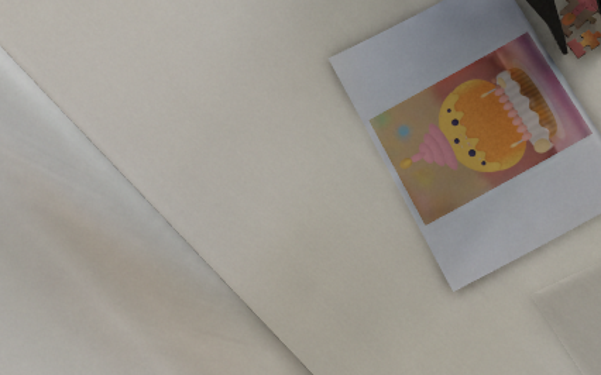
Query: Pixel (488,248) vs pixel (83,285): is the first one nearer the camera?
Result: No
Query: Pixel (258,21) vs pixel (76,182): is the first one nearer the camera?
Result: No
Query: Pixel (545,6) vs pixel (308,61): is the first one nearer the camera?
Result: Yes
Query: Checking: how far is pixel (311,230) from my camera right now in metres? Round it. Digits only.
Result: 0.71
